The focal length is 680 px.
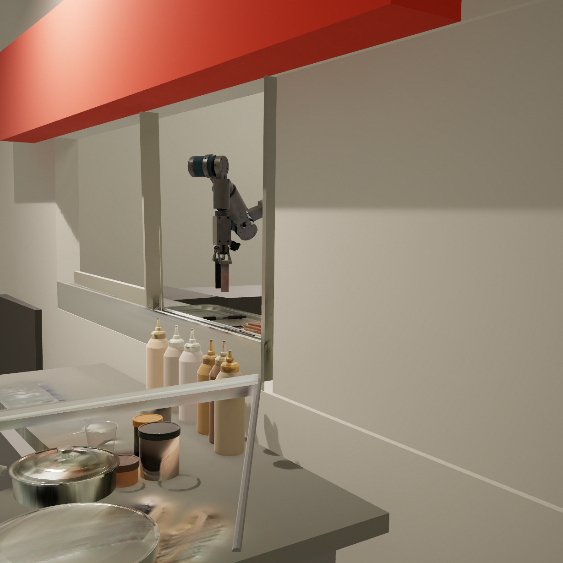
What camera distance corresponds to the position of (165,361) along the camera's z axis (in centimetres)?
149.3

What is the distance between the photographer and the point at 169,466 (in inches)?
44.12

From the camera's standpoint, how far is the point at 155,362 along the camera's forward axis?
5.079ft

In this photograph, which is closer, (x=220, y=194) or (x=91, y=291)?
(x=220, y=194)

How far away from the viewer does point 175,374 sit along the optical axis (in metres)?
1.49

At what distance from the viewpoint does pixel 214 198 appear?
1920mm

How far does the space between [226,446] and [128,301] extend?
0.78 meters

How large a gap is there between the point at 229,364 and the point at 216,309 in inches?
36.64

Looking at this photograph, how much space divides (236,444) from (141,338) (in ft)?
2.01

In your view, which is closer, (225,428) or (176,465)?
(176,465)

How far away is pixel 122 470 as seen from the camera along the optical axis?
1082 millimetres

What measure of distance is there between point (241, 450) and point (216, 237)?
2.590 feet

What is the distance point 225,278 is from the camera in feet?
6.23

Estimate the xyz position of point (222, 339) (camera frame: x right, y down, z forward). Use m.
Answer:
(-0.121, 0.120, 1.410)

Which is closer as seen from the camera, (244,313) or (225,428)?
(225,428)

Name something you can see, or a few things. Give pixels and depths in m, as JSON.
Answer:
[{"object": "black lidded jar", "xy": [159, 459], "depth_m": 1.112}, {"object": "tan squeeze bottle", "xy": [233, 427], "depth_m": 1.231}]

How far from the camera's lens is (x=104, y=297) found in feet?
6.48

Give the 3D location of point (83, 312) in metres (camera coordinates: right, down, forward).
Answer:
(-0.618, 0.096, 2.132)
